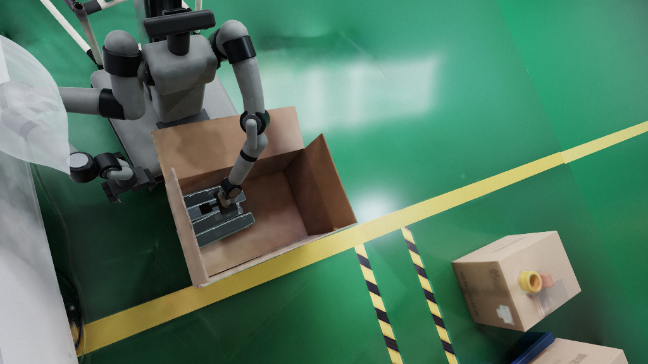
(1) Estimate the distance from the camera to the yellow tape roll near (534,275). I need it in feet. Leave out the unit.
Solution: 5.5
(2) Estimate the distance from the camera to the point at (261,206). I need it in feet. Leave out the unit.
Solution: 5.0
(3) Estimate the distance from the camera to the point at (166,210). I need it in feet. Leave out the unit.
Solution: 4.5
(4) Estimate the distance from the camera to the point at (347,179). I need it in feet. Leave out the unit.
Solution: 5.9
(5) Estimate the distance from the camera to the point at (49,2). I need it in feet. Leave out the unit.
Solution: 4.3
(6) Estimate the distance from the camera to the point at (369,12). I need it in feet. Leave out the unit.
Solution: 7.2
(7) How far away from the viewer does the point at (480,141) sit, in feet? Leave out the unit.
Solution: 7.6
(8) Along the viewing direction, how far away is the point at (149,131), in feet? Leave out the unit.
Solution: 4.1
